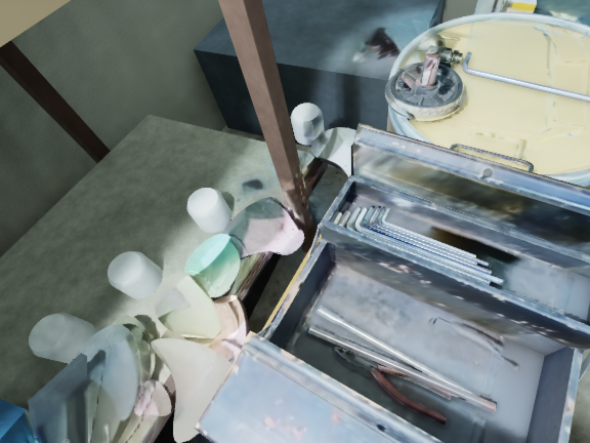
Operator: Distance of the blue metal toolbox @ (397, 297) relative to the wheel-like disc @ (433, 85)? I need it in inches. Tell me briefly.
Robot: About 13.5 in.
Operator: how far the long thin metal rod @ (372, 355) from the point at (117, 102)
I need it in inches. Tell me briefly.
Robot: Close to 38.1 in.
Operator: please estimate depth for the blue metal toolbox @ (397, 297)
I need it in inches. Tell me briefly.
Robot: Around 22.1 in.
